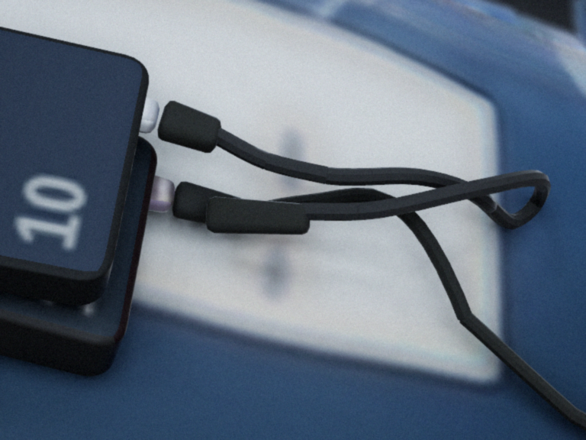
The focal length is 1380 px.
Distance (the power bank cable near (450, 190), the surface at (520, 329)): 0.05 m
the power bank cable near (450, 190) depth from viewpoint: 0.35 m
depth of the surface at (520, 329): 0.38 m
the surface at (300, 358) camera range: 0.36 m
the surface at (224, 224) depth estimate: 0.36 m
